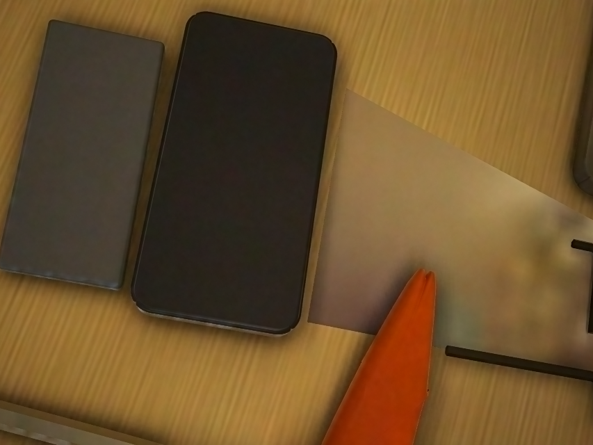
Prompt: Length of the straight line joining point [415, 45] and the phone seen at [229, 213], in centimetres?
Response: Around 10.8 cm, point to point.

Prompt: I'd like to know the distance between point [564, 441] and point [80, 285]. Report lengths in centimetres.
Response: approx 18.4 cm

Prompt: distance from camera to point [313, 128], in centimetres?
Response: Its depth is about 27.3 cm.

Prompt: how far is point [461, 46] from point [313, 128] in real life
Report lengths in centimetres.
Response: I get 7.8 cm.

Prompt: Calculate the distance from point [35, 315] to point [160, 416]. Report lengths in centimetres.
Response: I get 5.6 cm.

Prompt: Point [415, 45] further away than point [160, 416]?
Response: yes

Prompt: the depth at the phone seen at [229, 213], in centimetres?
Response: Somewhere near 25.9 cm.

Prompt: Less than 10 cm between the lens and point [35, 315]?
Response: no

